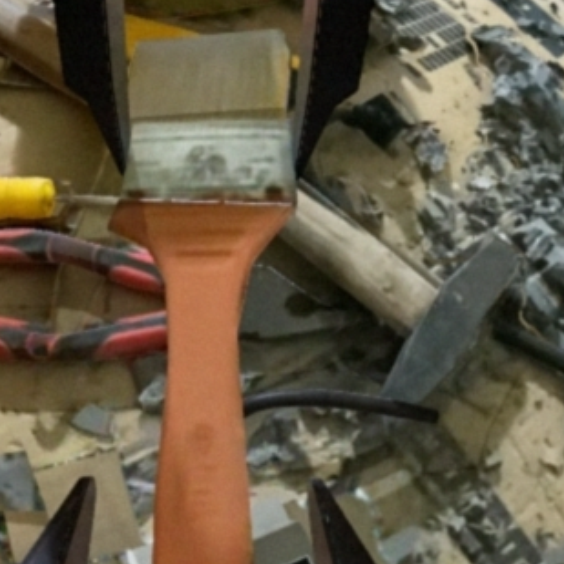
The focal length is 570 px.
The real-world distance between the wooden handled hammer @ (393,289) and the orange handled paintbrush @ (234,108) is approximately 11.5 cm.
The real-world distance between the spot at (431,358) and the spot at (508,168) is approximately 13.5 cm.
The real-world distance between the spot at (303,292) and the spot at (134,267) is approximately 7.5 cm.
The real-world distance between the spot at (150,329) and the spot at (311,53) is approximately 14.3 cm.
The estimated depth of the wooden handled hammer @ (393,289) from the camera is 23.7 cm.
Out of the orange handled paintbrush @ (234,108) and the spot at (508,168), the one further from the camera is the spot at (508,168).
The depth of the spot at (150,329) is 22.8 cm.
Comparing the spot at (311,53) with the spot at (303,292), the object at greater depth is the spot at (303,292).
